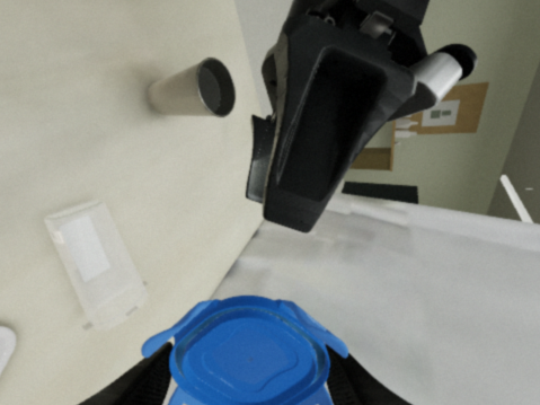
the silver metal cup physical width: 3.0 inches
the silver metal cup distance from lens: 14.9 inches
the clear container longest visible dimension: 7.0 inches
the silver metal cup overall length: 6.1 inches
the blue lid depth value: 5.0 inches
